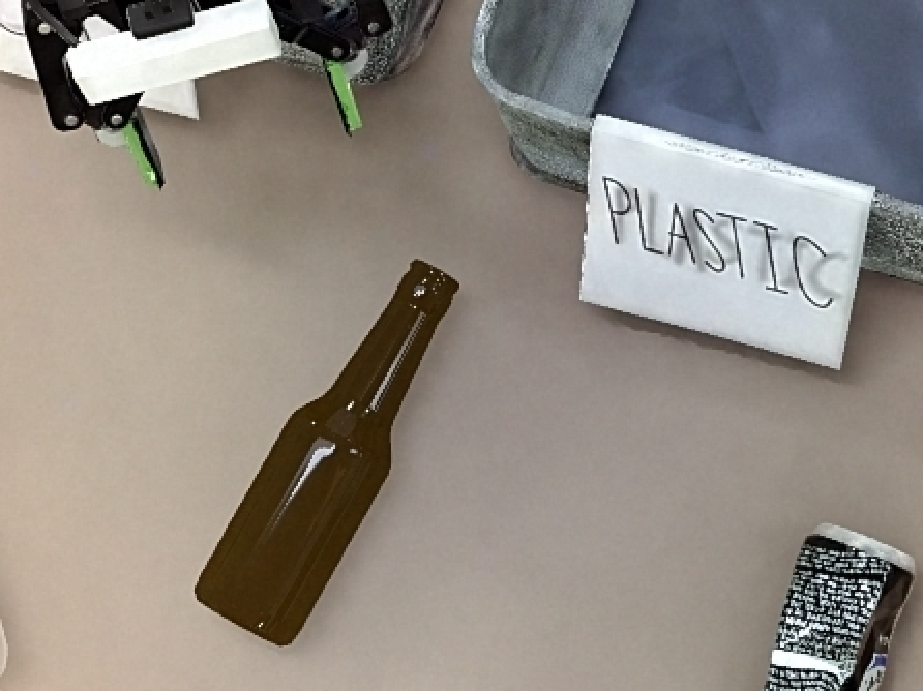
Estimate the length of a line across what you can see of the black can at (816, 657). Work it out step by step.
True size ~ 5.1 cm
Edges: (774, 643), (881, 680)
Size in pixels = sqrt((881 - 774)**2 + (680 - 643)**2) = 113 px
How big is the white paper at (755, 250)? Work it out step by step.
True size ~ 12.6 cm
Edges: (585, 205), (856, 278)
Size in pixels = sqrt((856 - 585)**2 + (278 - 205)**2) = 281 px
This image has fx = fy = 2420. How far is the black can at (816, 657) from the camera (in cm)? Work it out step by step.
Depth = focal length * true size / size in pixels = 2420 * 5.1 / 113 = 109.2 cm
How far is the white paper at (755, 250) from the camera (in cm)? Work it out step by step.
Depth = focal length * true size / size in pixels = 2420 * 12.6 / 281 = 108.5 cm
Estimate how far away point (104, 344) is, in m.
1.210
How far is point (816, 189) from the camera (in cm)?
103.0
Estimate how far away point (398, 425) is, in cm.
116.3
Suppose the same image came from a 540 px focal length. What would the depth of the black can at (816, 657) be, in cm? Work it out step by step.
Depth = focal length * true size / size in pixels = 540 * 5.1 / 113 = 24.4 cm
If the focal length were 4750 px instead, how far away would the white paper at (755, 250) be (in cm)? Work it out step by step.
Depth = focal length * true size / size in pixels = 4750 * 12.6 / 281 = 213.0 cm
